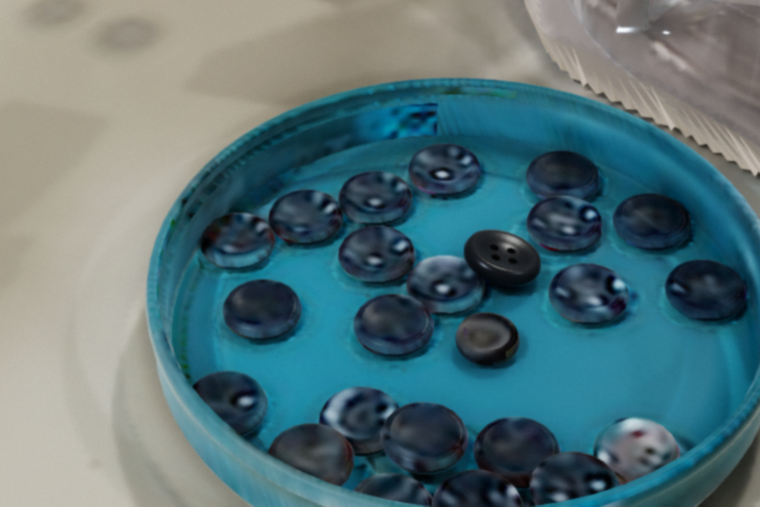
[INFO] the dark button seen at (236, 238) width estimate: 1.3 centimetres
